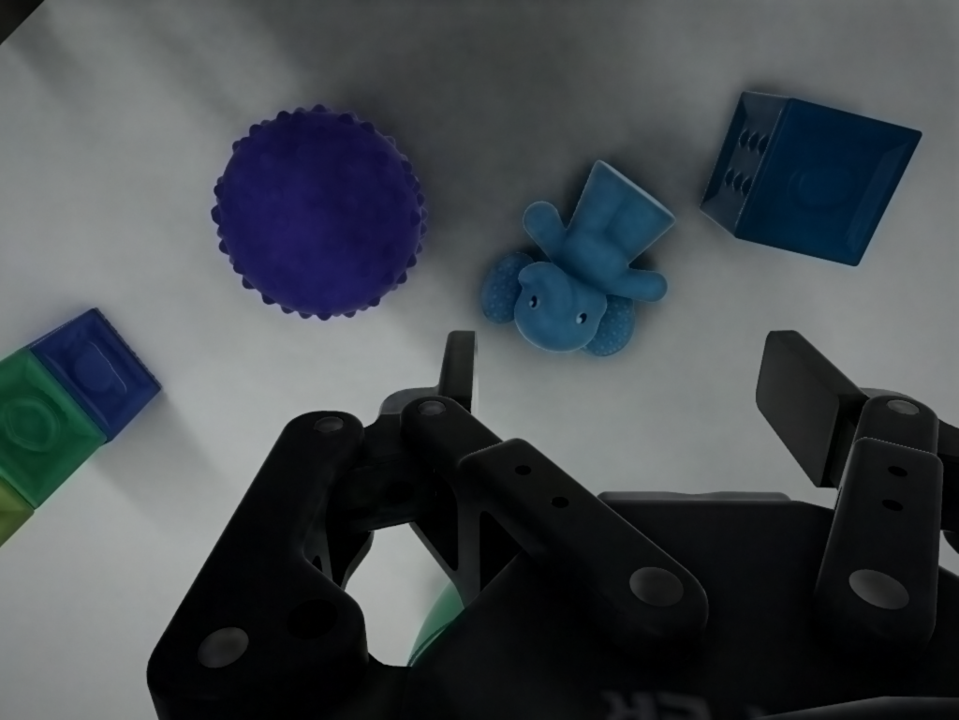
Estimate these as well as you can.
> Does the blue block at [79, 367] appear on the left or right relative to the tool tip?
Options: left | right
left
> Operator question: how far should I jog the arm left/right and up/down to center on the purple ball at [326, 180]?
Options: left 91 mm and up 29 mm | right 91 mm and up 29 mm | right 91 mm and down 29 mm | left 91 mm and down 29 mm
left 91 mm and up 29 mm
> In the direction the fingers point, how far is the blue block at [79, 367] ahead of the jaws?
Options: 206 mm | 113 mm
113 mm
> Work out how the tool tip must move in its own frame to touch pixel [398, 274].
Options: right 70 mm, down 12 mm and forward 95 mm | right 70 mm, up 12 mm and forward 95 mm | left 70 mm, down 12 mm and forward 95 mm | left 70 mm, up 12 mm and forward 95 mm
left 70 mm, down 12 mm and forward 95 mm
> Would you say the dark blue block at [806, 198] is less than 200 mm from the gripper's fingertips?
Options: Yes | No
Yes
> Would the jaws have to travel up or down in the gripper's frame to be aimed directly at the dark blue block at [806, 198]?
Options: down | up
up
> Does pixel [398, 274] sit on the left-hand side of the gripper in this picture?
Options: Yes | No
Yes
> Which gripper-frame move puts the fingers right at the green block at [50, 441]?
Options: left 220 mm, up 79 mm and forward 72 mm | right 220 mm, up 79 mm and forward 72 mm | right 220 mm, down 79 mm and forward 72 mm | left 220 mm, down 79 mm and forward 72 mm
left 220 mm, down 79 mm and forward 72 mm
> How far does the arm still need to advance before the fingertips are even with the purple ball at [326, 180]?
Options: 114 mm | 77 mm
77 mm
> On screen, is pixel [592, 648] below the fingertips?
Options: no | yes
yes
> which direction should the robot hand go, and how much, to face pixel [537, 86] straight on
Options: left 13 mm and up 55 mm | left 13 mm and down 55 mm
left 13 mm and up 55 mm
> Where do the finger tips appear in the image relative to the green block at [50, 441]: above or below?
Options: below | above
above
